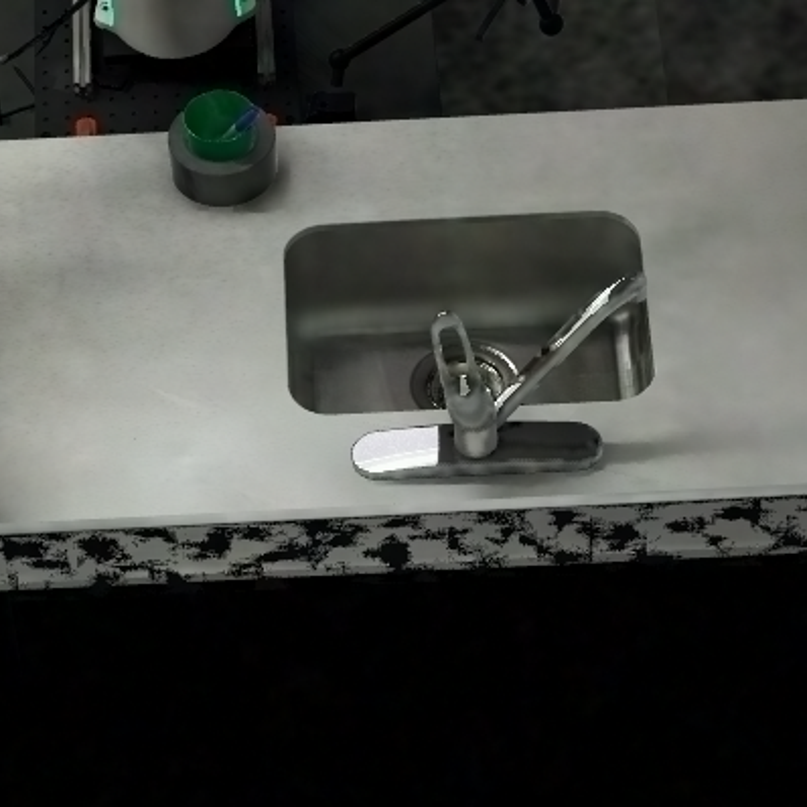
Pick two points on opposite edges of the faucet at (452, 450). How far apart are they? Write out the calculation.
Real size ≈ 25.6 cm
Edge pixels: (350, 455), (602, 443)
Size in the image = sqrt((602 - 350)^2 + (455 - 443)^2) = 252 px
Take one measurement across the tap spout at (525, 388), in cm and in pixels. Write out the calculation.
Real size ≈ 25.7 cm
Edge pixels: (459, 451), (646, 275)
Size in the image = sqrt((646 - 459)^2 + (451 - 275)^2) = 257 px
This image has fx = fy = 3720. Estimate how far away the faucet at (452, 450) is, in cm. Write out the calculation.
Distance = focal length * real size / size in the image = 3720 * 25.6 / 252 = 377.9 cm
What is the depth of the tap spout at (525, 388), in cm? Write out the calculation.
Distance = focal length * real size / size in the image = 3720 * 25.7 / 257 = 372.0 cm
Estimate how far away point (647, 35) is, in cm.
537.2
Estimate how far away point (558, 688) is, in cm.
417.3
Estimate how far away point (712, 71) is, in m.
5.319
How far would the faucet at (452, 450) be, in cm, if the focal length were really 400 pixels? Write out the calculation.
Distance = focal length * real size / size in the image = 400 * 25.6 / 252 = 40.6 cm
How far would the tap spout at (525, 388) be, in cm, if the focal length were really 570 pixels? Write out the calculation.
Distance = focal length * real size / size in the image = 570 * 25.7 / 257 = 57.0 cm
